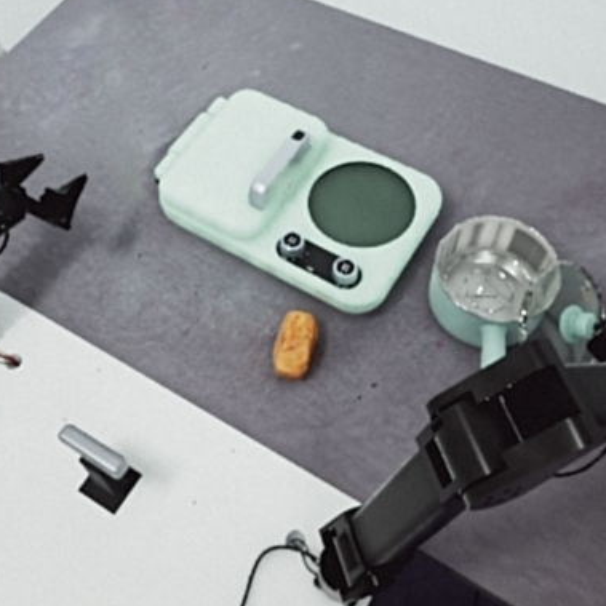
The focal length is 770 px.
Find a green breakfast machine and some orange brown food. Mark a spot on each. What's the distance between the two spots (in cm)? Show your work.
Green breakfast machine: pixel (338, 239), depth ~ 110.5 cm
Orange brown food: pixel (293, 342), depth ~ 102.0 cm
Gap in the image plane ~ 15.5 cm
Depth gap = 110.5 - 102.0 = 8.5 cm
Total distance = sqrt(gap in the image plane**2 + depth gap**2) = sqrt(15.5**2 + 8.5**2) = 17.7 cm
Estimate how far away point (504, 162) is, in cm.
122.3
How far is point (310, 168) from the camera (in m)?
1.159
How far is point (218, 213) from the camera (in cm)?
109.1
